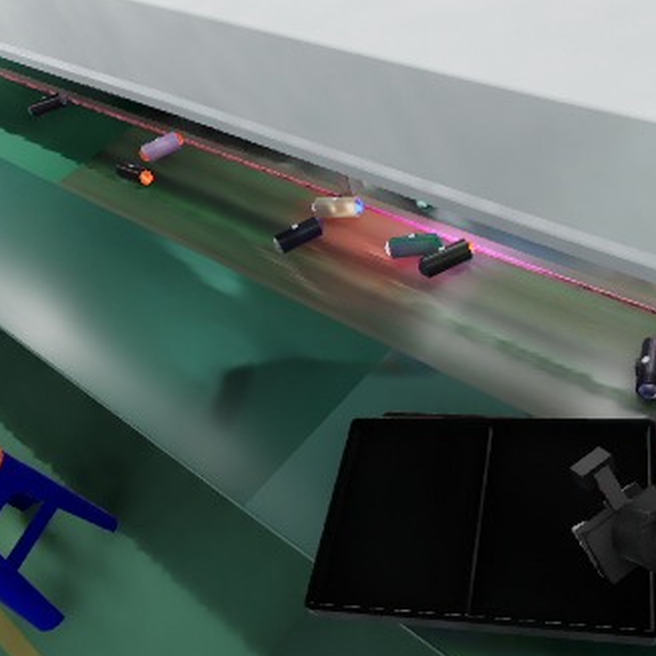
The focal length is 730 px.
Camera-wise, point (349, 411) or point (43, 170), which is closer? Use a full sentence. When point (349, 411) and point (43, 170) are compared by distance to the camera, the closer is point (349, 411).
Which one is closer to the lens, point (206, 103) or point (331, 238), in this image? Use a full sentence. Between point (331, 238) and point (206, 103), the nearer to the camera turns out to be point (206, 103).
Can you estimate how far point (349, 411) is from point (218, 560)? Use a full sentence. Between point (218, 560) and point (349, 411), the distance is 3.2ft.
